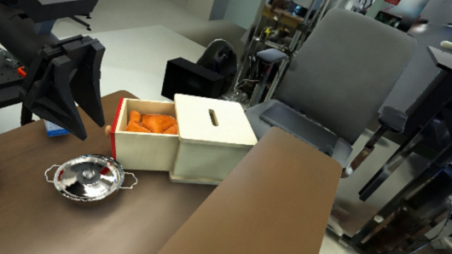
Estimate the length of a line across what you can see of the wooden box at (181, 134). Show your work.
True span ≈ 18.0 cm
Opposite edges: (174, 182), (187, 95)
Span in the image = √((187 - 174)² + (182 - 95)²) = 88 px
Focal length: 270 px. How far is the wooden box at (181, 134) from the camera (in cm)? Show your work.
Distance from the camera = focal length · true span / span in the image = 270 · 18.0 / 88 = 55.2 cm
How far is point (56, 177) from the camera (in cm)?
41.9
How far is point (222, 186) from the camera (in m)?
0.371
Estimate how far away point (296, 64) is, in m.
1.405
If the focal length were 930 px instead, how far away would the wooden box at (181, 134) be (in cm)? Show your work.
Distance from the camera = focal length · true span / span in the image = 930 · 18.0 / 88 = 190.2 cm
